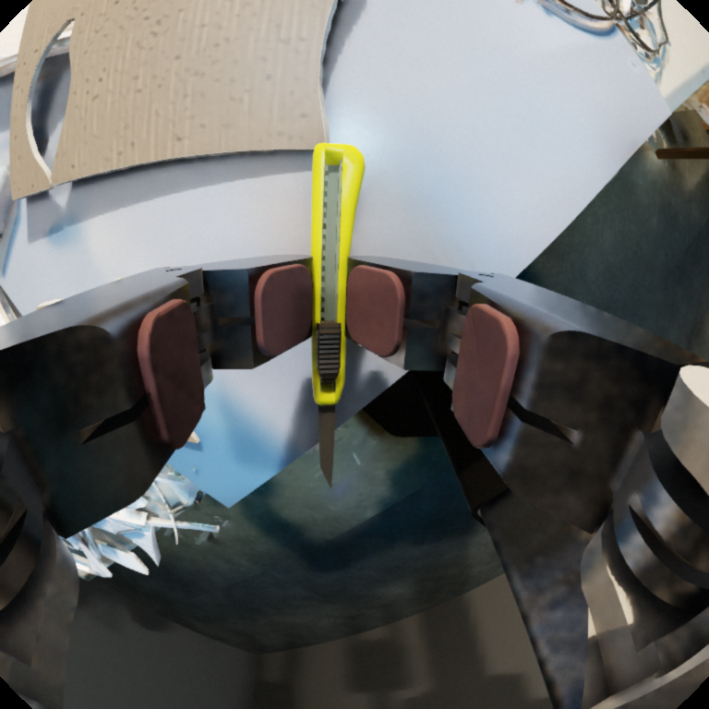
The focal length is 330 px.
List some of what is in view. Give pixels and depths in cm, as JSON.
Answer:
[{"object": "yellow utility knife", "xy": [328, 240], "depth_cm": 12.9}]

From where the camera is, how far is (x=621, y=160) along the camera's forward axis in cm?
13.9

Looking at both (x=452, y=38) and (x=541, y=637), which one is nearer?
(x=452, y=38)

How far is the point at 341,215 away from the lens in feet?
0.40

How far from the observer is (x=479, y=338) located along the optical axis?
67mm

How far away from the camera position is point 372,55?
0.12 metres

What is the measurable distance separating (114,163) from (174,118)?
0.146 ft

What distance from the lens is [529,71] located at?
0.12m

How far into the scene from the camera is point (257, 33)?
0.10 meters

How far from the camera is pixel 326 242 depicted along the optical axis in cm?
12.9

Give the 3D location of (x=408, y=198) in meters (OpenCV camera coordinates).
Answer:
(0.028, -0.081, 0.155)

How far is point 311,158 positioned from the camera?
14.7 cm

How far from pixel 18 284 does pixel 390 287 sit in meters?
0.29

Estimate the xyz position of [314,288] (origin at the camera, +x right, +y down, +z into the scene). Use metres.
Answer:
(-0.017, -0.027, 0.134)

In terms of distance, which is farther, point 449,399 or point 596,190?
point 449,399

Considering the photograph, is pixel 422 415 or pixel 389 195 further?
pixel 422 415

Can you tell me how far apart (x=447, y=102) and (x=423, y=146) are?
1.23 inches
